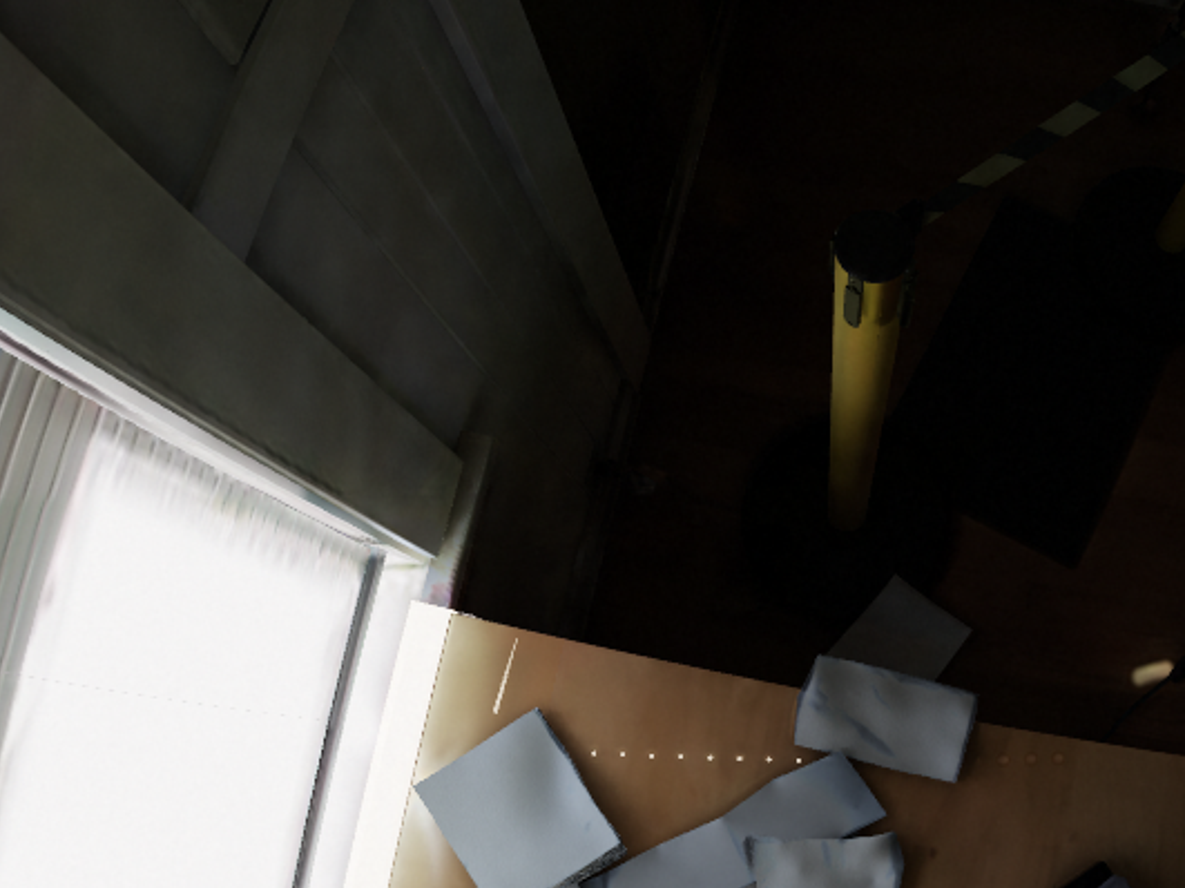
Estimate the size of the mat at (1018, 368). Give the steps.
Physical span ≈ 39.3 cm
Edges: (937, 327), (1133, 427)
Span in pixels = √((1133 - 937)² + (427 - 327)²) = 220 px
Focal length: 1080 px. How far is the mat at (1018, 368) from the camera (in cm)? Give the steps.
Distance from the camera = focal length × physical span / span in pixels = 1080 × 39.3 / 220 = 192.9 cm
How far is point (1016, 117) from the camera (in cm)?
197.2
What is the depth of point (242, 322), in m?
0.695
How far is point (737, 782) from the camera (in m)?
1.001
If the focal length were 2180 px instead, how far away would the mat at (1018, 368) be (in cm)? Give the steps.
Distance from the camera = focal length × physical span / span in pixels = 2180 × 39.3 / 220 = 389.4 cm
